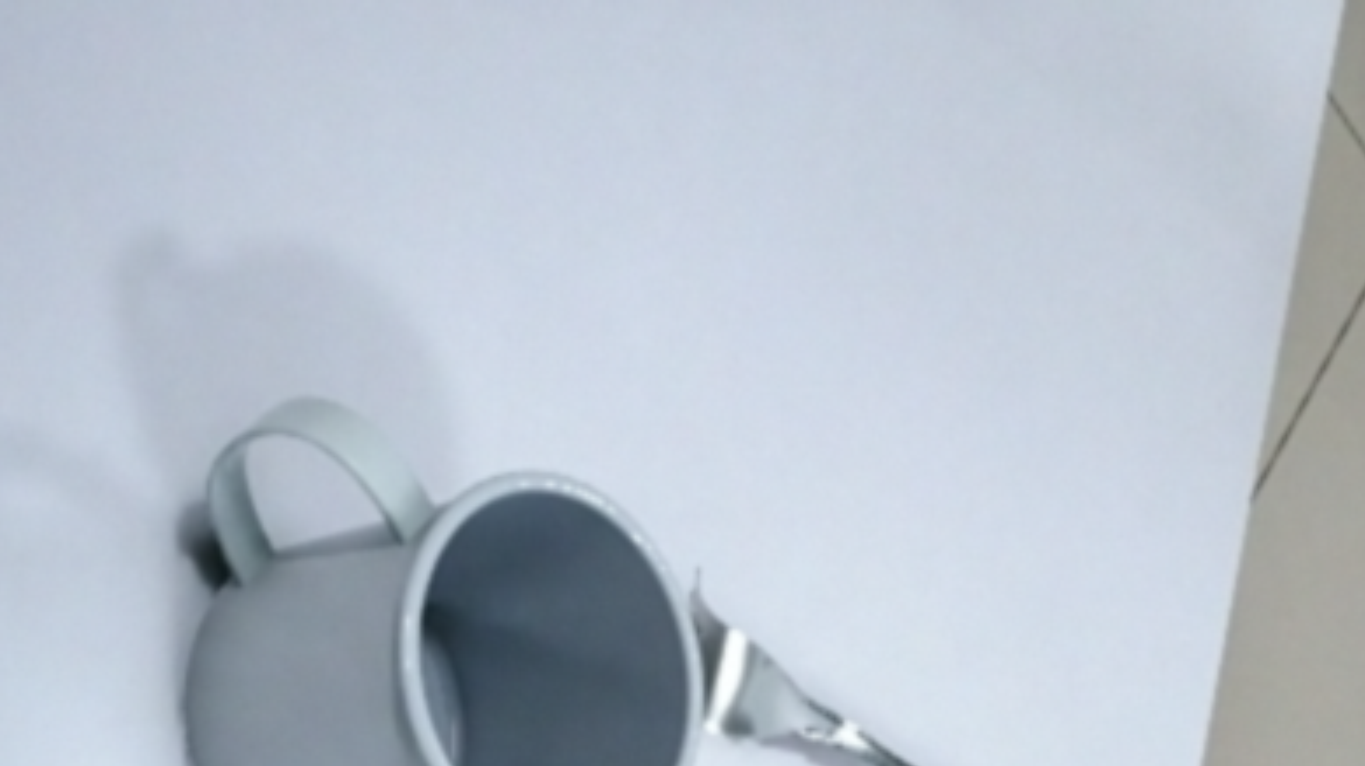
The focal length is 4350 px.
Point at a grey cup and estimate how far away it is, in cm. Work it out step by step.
Location: (393, 673)
Opposite edges: (196, 631), (702, 687)
Apparent size = √((702 − 196)² + (687 − 631)²) = 509 px
Real size ≈ 11.4 cm
Distance = focal length × real size / apparent size = 4350 × 11.4 / 509 = 97.4 cm
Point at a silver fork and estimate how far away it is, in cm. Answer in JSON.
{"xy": [747, 673], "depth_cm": 111.0}
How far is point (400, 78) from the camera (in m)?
1.051
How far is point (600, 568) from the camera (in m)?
0.987
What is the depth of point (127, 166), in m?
0.986
